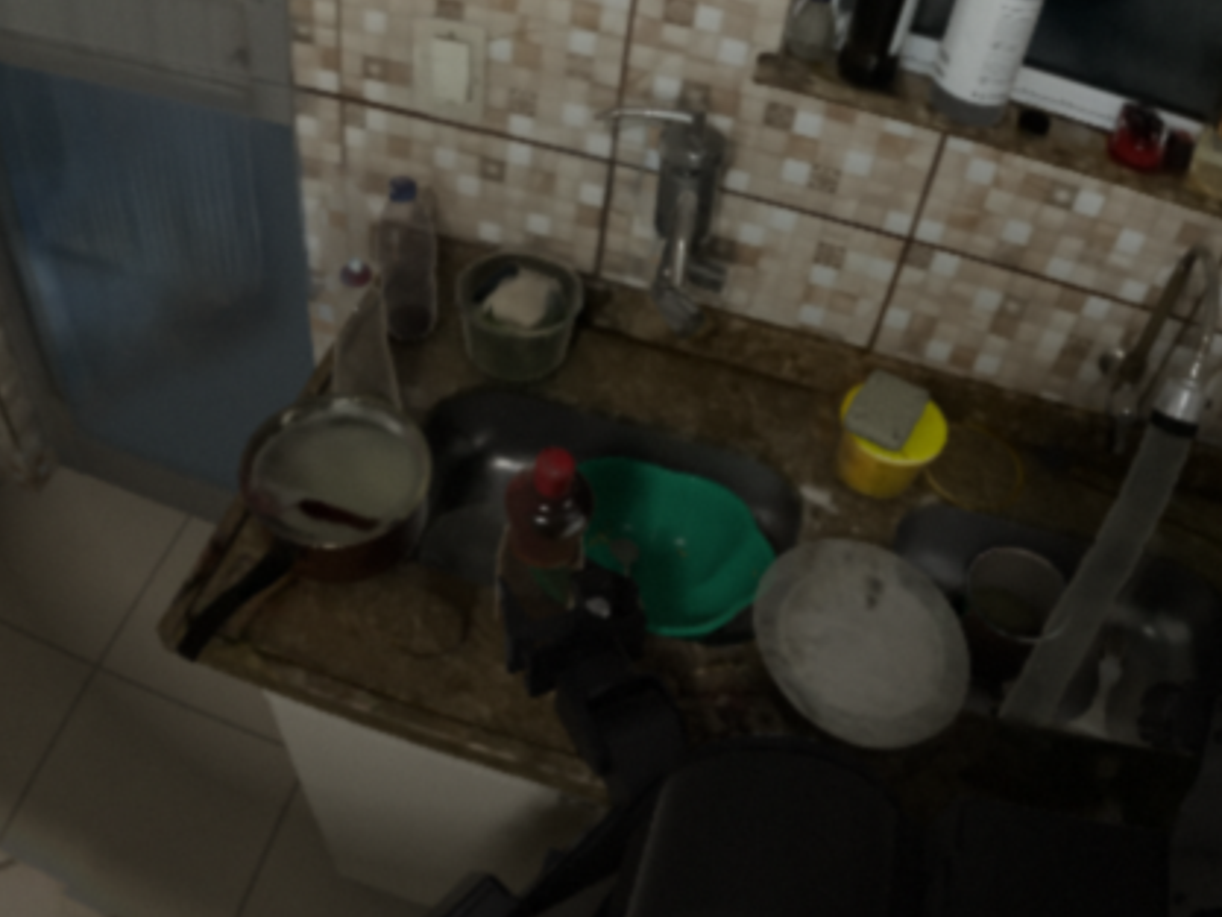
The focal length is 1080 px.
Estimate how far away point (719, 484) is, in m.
1.202
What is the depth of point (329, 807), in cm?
123.4
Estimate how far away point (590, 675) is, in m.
0.785
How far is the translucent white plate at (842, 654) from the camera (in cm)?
103.0
